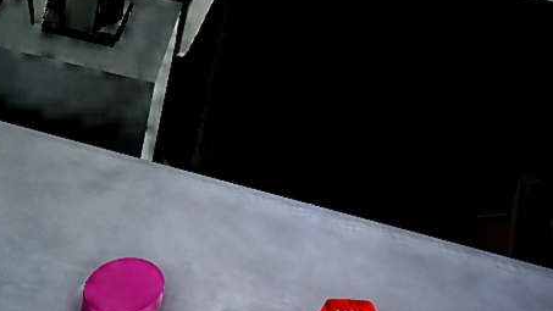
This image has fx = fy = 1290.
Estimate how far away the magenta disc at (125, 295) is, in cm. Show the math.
Real size ≈ 4.6 cm
Edge pixels: (83, 295), (162, 295)
Size in the image = 162 - 83 = 79 px
Depth = focal length · real size / size in the image = 1290 · 4.6 / 79 = 75.1 cm
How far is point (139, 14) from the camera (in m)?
1.067
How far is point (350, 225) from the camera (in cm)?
86.0
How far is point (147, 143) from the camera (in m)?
1.049
